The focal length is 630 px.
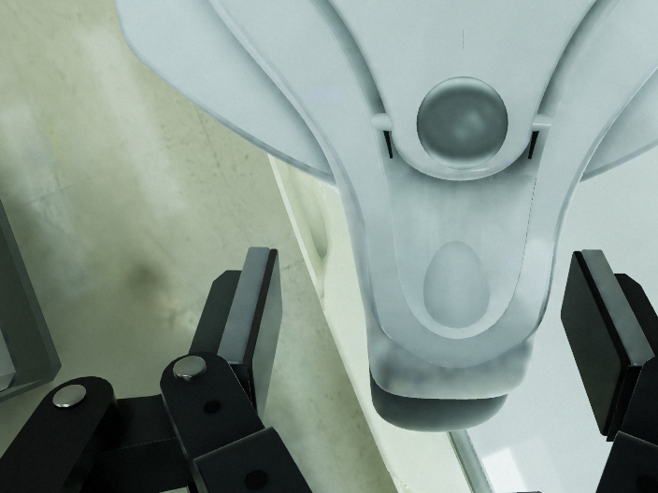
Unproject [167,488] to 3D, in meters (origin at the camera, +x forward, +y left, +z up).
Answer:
(0.117, 0.028, -0.043)

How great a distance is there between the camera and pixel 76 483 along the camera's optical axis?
99mm

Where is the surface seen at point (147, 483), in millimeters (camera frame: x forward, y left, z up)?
(115, 31, -41)

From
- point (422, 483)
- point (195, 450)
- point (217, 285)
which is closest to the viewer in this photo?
point (195, 450)

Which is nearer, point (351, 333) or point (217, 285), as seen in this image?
point (217, 285)

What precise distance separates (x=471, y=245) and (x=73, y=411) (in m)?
0.074

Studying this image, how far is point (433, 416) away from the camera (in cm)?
14.3

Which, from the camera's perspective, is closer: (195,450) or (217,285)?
(195,450)

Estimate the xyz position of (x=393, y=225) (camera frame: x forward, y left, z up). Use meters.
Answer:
(0.108, -0.011, 0.004)

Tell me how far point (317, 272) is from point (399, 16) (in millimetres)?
292

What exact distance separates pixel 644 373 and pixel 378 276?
5.0cm

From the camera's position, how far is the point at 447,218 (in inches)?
4.58

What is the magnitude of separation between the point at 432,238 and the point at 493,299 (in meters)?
0.016

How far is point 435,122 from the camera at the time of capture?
10.3 cm

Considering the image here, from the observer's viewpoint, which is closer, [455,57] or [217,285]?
[455,57]

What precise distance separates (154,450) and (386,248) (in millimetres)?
52

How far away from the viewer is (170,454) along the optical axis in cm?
11.2

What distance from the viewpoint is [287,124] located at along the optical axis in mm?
118

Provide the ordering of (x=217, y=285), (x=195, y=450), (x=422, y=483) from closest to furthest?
(x=195, y=450)
(x=217, y=285)
(x=422, y=483)

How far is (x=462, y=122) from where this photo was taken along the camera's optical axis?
0.336 feet

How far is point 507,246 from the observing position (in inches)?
4.35

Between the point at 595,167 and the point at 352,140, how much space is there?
0.046 metres

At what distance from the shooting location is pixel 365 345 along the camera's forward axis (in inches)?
14.16
